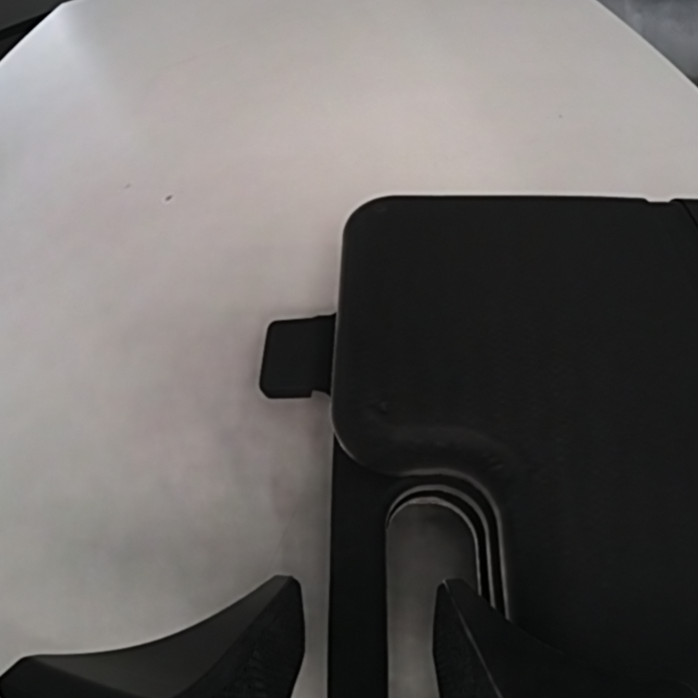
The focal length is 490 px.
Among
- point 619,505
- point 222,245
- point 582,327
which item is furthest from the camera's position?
point 222,245

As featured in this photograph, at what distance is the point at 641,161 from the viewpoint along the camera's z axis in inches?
8.87

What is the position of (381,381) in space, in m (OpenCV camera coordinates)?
(0.007, 0.007, 0.112)

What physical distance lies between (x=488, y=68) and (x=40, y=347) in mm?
317

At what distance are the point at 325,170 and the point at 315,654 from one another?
0.213m

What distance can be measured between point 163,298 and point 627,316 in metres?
0.178

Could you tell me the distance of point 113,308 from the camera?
8.03 inches

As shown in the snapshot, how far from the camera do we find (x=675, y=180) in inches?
8.50

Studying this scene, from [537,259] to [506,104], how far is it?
189 mm

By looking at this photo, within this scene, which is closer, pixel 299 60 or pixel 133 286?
pixel 133 286

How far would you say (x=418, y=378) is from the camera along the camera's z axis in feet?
0.363

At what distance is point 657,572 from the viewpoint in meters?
0.081

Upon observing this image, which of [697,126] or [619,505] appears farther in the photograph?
[697,126]

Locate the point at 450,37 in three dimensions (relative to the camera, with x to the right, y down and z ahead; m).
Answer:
(0.075, -0.235, 0.316)

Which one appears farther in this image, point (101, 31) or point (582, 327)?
point (101, 31)

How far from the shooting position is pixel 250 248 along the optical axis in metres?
0.215

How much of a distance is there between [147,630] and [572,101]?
0.345 meters

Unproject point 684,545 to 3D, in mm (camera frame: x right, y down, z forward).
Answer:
(68, 45, 82)

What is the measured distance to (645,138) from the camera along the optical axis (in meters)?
0.236

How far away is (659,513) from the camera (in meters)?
0.087

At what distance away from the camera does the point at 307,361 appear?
14.8 centimetres

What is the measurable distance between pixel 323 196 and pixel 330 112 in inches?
3.01

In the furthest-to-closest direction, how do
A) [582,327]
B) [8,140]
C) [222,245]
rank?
[8,140]
[222,245]
[582,327]
